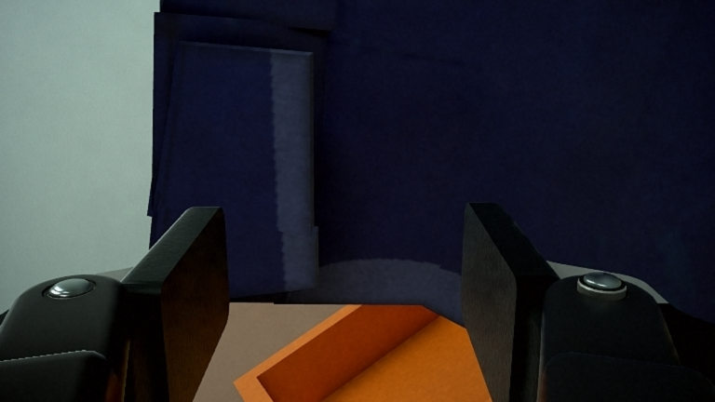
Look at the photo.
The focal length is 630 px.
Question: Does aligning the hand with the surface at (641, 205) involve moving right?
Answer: yes

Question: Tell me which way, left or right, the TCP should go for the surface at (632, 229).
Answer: right

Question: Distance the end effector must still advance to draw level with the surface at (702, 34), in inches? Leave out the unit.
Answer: 7

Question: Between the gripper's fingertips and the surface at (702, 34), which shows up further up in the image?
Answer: the surface at (702, 34)

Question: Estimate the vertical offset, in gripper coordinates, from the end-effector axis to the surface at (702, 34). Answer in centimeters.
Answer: up: 4

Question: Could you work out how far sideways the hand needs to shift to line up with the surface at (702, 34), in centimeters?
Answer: right: 15

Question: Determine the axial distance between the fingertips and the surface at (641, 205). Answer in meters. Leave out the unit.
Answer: 0.18

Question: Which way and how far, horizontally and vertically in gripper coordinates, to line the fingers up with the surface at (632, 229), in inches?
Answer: right: 5, down: 2

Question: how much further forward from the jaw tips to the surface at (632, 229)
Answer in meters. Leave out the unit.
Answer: 0.18

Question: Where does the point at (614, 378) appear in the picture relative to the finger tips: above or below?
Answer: below

